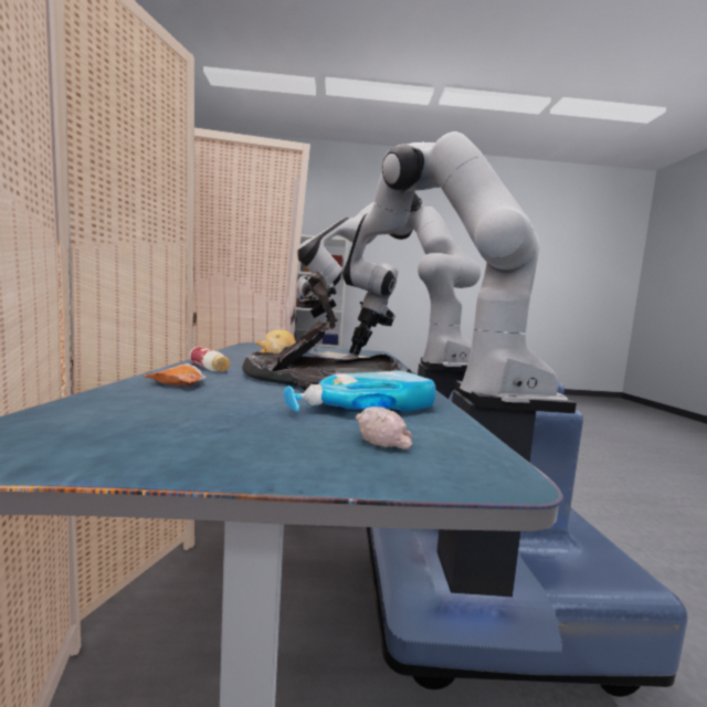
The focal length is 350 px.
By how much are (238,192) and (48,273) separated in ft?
3.542

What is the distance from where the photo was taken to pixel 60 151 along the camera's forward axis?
31.73 inches

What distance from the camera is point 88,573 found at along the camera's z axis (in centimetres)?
96.5

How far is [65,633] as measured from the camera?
0.875 m

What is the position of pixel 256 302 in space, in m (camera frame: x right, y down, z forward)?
(-0.465, -0.247, 1.706)

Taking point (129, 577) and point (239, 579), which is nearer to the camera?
point (239, 579)

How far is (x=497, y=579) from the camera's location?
79.7cm

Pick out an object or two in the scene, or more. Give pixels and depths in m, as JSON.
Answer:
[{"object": "dark backpack", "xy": [292, 358], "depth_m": 0.853}, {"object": "blue pump detergent bottle", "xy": [403, 394], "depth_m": 0.625}]

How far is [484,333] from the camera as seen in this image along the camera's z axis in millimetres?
774

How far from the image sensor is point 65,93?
2.640 feet

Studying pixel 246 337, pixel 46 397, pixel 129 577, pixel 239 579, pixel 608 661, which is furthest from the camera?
pixel 246 337

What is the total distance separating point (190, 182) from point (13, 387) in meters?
0.826

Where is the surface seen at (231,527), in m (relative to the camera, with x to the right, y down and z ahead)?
(-0.177, 0.252, 0.515)

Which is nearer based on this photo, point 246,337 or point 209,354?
point 209,354

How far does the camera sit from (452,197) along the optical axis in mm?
808

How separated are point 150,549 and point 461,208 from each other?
137.6cm

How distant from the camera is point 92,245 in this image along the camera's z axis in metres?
0.890

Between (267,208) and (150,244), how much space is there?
0.751 metres
